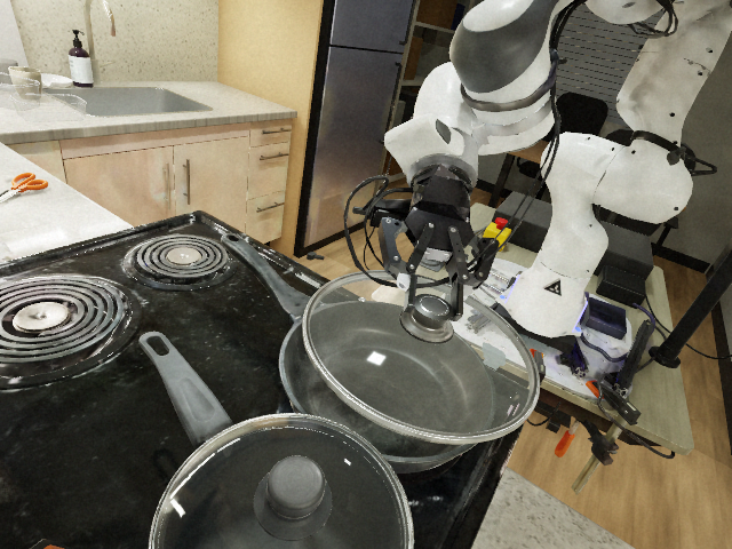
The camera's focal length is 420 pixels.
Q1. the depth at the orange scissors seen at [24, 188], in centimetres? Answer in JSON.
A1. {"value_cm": 95.5}

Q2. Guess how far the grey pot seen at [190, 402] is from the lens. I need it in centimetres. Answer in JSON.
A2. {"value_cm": 39.8}

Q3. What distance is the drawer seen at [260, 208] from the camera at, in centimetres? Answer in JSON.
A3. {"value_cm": 228.4}

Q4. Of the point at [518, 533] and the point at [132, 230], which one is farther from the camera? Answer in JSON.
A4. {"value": "point at [132, 230]"}

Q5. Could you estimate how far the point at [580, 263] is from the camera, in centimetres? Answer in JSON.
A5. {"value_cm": 81.6}

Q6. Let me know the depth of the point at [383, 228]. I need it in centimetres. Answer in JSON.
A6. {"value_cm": 47.0}

